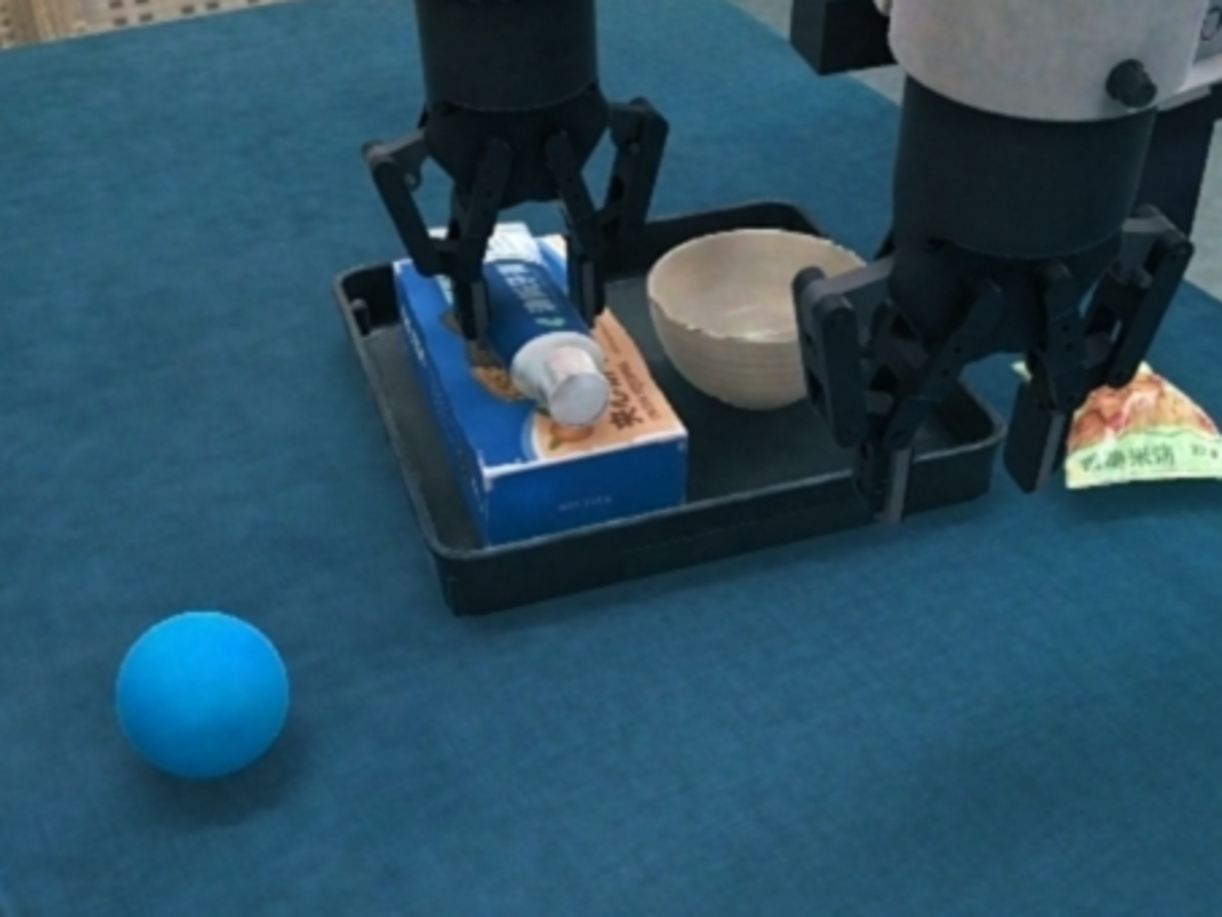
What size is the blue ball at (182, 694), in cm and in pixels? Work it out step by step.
True size ~ 6.4 cm
Opposite edges: (115, 694), (287, 694)
Size in pixels = 287 - 115 = 172 px
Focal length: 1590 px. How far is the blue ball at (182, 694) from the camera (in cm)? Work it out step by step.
Depth = focal length * true size / size in pixels = 1590 * 6.4 / 172 = 59.2 cm
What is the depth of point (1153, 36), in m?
0.425
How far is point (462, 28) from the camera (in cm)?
63.4
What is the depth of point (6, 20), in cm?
134.0
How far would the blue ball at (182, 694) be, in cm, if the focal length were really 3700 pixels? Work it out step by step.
Depth = focal length * true size / size in pixels = 3700 * 6.4 / 172 = 137.7 cm
